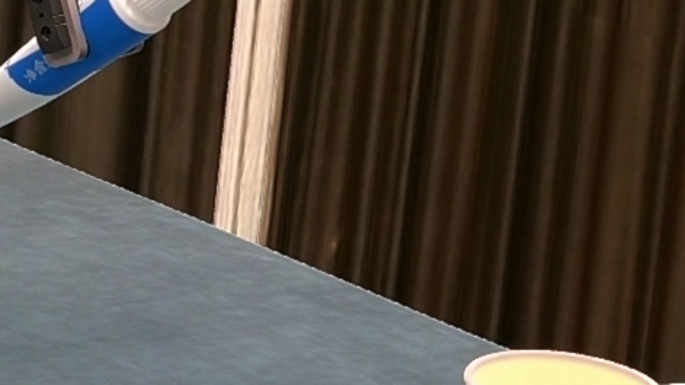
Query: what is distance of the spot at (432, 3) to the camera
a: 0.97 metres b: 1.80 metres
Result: b
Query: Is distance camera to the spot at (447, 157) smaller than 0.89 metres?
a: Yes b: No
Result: b
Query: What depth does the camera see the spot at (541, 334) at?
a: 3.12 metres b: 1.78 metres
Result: b
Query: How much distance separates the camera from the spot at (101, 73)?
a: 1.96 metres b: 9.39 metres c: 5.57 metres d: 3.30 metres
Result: a
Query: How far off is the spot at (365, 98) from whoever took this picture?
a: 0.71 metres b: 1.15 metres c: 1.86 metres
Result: c
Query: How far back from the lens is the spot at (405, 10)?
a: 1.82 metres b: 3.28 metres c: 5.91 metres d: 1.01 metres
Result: a
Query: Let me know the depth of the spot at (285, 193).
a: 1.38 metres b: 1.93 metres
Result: b
